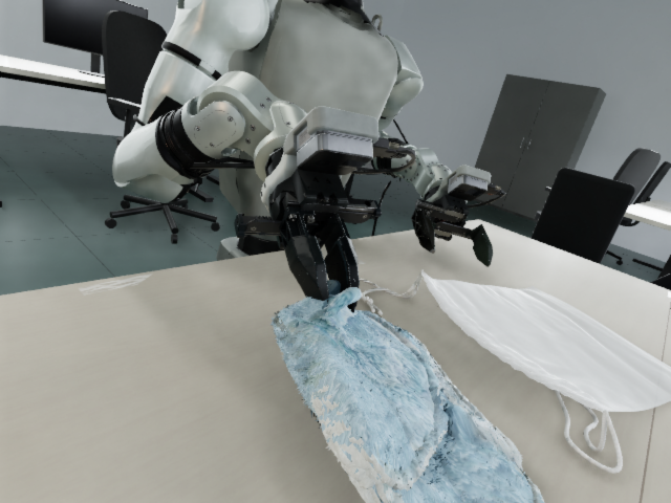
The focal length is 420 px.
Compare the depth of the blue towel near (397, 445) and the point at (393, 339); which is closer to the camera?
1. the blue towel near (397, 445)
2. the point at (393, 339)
1
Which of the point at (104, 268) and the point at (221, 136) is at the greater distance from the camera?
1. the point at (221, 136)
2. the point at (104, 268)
2
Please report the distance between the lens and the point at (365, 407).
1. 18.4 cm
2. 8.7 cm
1
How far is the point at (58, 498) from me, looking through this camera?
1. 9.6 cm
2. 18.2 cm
2
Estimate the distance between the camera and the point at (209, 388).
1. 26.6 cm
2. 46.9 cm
1
